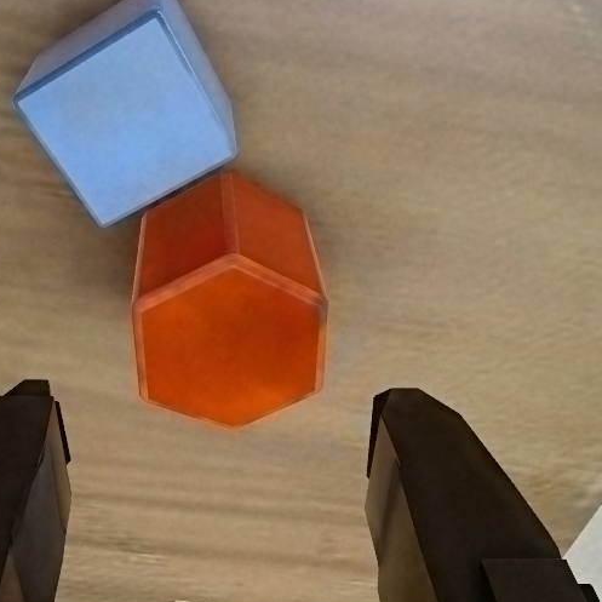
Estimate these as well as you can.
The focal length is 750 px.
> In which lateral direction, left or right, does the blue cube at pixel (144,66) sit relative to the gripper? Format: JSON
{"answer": "left"}
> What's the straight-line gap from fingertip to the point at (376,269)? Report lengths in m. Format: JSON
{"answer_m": 0.076}
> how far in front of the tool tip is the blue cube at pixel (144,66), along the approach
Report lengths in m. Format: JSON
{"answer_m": 0.035}
